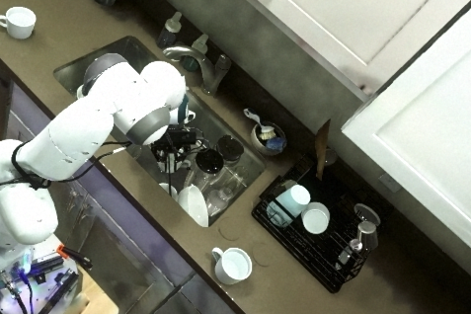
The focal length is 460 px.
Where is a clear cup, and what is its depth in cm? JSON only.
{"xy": [369, 232], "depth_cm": 130.4}
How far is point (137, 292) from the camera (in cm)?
166.8
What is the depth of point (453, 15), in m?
0.920
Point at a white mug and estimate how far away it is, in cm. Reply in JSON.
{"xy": [14, 16], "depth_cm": 154.3}
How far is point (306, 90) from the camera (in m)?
1.622
